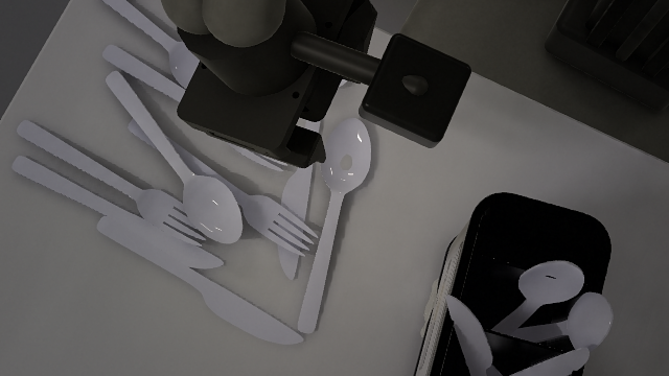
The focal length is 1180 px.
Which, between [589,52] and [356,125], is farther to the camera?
[589,52]

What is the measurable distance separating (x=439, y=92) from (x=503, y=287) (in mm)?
228

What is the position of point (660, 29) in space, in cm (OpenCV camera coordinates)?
(33.4, -16.2, 121.1)

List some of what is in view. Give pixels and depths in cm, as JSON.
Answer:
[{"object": "white fork", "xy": [116, 53], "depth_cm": 82.2}, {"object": "white spoon", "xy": [592, 309], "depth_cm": 64.1}, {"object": "white knife", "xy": [178, 248], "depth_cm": 79.7}]

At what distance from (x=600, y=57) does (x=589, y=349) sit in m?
0.724

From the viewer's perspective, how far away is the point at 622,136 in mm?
1366

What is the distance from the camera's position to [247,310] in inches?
31.10

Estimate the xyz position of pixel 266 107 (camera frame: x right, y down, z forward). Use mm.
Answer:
(-34, -41, 595)

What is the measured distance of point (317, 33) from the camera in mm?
598

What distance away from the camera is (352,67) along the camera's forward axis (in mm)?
563

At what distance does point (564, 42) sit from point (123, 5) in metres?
0.646

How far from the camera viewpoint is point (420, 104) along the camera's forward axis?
556mm

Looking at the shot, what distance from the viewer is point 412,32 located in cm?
139.4

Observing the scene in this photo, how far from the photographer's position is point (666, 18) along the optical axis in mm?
1181

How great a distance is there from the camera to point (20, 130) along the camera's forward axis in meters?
0.810

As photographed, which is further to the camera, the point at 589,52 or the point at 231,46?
the point at 589,52

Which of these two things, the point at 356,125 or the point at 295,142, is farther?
the point at 356,125

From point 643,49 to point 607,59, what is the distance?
45mm
